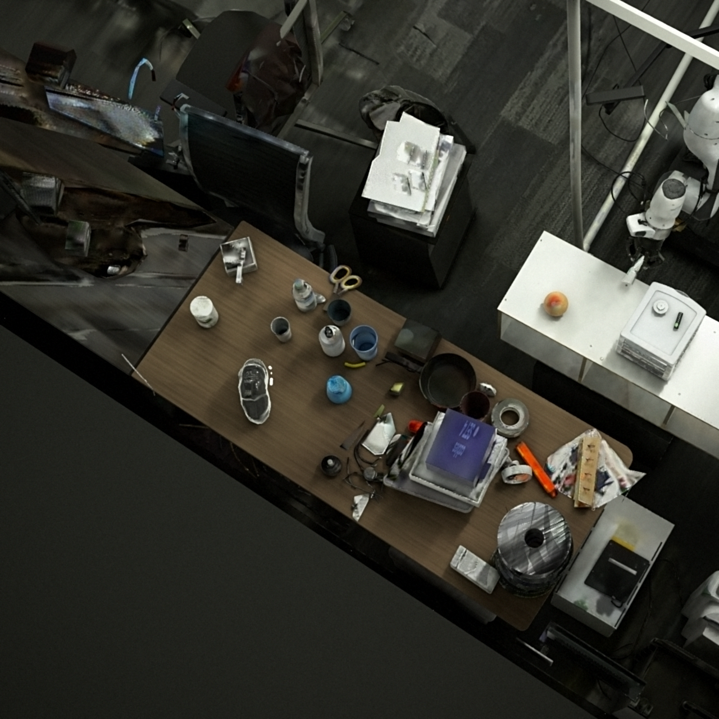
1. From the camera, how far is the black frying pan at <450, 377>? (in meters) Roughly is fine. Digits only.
4.6
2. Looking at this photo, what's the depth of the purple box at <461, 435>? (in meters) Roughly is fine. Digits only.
4.3
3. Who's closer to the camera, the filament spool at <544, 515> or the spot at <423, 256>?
filament spool at <544, 515>
